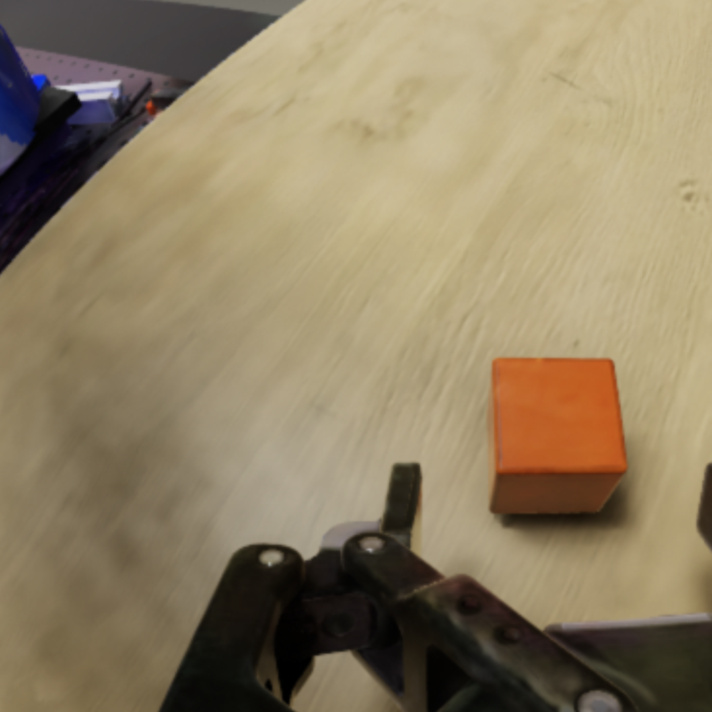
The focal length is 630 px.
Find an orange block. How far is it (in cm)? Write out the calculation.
Pixel: (537, 419)
Edge pixels: (488, 435), (623, 435)
Span in pixels = 623 - 488 = 135 px
Real span ≈ 4.1 cm
Distance = focal length * real span / span in pixels = 630 * 4.1 / 135 = 19.1 cm
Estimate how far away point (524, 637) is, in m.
0.08
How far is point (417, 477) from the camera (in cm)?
14.7
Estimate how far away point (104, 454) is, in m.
0.23
